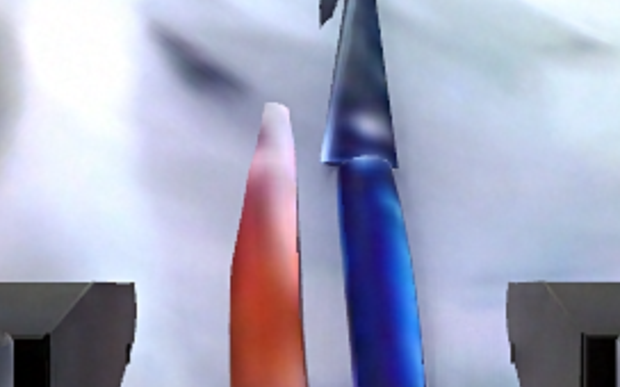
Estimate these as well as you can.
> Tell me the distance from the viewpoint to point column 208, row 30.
I'd estimate 20.7cm.
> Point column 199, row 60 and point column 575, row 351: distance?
Just about 9.6cm.
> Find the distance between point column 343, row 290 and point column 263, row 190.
It comes to 1.9cm.
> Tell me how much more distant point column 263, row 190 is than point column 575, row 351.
7.3cm behind.
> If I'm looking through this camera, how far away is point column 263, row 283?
About 19.0cm from the camera.
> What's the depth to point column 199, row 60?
20.4cm from the camera.
